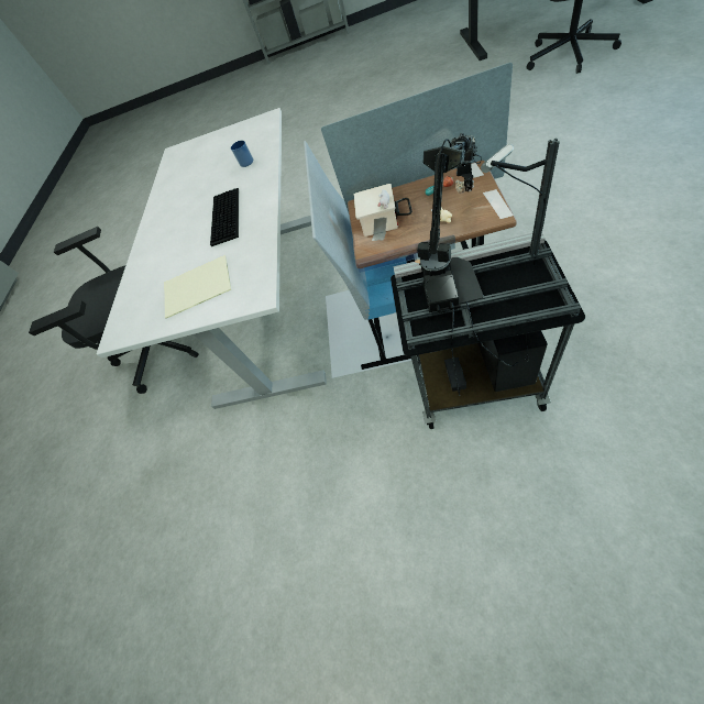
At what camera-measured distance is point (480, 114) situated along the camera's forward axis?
1390 mm

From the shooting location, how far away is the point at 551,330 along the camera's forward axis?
5.827ft

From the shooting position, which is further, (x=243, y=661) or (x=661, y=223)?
(x=661, y=223)

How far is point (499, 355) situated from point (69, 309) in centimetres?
183.9

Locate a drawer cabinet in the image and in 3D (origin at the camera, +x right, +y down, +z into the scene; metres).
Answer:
[381, 220], at (0.110, -0.496, 1.414)

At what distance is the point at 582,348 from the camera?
5.554ft

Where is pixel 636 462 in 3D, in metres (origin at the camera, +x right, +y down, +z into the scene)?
(1.071, 0.416, 1.411)

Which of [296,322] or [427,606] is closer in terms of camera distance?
[427,606]

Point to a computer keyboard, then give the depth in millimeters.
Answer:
[226, 216], 1670 millimeters

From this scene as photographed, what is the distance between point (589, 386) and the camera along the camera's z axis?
1.60 meters

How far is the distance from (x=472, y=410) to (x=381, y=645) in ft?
3.14

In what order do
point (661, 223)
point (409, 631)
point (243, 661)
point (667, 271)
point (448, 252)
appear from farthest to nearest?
point (661, 223) → point (667, 271) → point (243, 661) → point (409, 631) → point (448, 252)

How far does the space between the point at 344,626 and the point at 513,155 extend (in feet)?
9.17

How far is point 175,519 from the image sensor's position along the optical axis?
70.24 inches

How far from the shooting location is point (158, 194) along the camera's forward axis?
6.523 feet

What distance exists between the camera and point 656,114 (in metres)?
2.33

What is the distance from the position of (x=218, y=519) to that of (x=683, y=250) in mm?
2555

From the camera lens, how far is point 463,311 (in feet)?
3.80

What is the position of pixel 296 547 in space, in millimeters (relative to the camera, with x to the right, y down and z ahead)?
(-233, 821, 1576)
